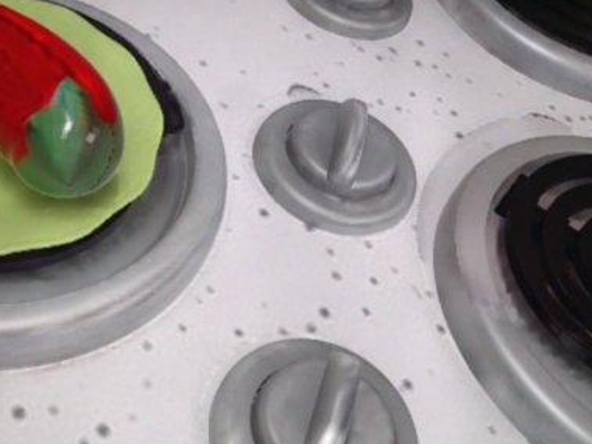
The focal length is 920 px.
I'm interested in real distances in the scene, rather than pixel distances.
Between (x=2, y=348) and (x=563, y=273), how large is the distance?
161 mm

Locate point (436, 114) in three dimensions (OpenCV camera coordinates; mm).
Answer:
(50, -39, 330)

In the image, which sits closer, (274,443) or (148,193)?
(274,443)

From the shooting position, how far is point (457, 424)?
25.1 cm

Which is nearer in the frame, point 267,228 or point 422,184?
point 267,228

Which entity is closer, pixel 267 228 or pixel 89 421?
pixel 89 421

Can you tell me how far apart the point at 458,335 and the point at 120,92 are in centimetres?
11.9

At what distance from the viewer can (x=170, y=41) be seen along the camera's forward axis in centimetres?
31.3

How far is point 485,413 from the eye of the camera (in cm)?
25.6

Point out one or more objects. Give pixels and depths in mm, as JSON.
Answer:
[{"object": "stove knob", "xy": [340, 134], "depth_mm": 282}]

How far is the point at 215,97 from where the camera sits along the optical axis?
30.2 cm

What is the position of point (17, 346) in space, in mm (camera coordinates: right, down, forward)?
(-66, 30, 216)

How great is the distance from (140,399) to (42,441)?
0.085ft

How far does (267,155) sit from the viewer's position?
284 millimetres

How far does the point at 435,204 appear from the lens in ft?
0.988

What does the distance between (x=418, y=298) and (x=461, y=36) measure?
0.135 meters

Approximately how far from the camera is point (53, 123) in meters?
0.205

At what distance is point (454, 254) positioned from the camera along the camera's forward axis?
27.5cm
